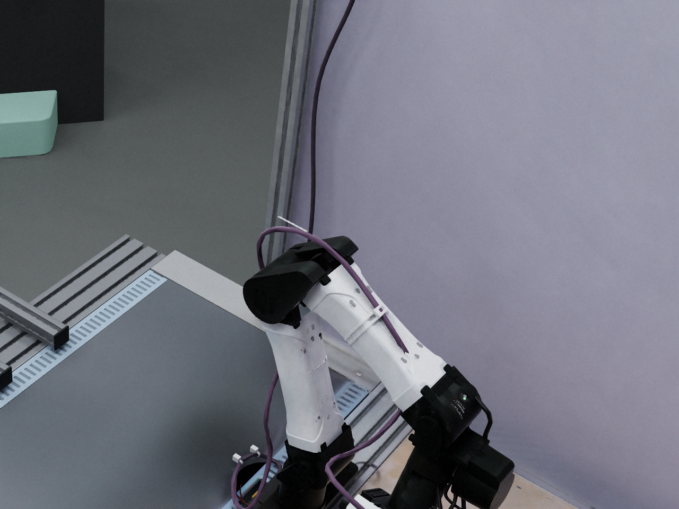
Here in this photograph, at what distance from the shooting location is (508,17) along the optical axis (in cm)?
159.3

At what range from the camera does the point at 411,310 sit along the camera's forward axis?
1942mm

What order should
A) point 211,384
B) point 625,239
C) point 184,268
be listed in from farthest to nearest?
point 184,268 → point 211,384 → point 625,239

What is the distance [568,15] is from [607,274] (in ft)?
1.17

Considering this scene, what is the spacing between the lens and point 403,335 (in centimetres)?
150.9

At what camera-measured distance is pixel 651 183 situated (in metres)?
1.59

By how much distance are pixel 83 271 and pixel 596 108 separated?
0.94 m

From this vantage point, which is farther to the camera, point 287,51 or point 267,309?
point 287,51

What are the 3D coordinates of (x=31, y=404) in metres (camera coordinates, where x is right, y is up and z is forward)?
(-0.449, -0.218, 1.881)

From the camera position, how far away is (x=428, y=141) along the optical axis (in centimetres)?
176.1

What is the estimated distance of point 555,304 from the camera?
1772 millimetres

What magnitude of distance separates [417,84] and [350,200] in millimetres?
245

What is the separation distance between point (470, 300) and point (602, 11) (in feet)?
1.67

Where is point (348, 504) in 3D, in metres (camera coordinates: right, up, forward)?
(0.011, -0.303, 1.563)

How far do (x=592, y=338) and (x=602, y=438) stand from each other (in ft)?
0.56

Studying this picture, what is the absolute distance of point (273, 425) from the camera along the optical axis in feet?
6.25

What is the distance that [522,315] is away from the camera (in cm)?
181.7

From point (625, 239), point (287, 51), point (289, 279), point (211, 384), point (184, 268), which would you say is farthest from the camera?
point (184, 268)

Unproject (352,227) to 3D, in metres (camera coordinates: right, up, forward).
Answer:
(0.019, 0.041, 1.924)

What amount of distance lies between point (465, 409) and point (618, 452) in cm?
43.1

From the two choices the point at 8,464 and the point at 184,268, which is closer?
the point at 8,464

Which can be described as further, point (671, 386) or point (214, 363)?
point (214, 363)

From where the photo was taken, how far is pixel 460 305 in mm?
1877
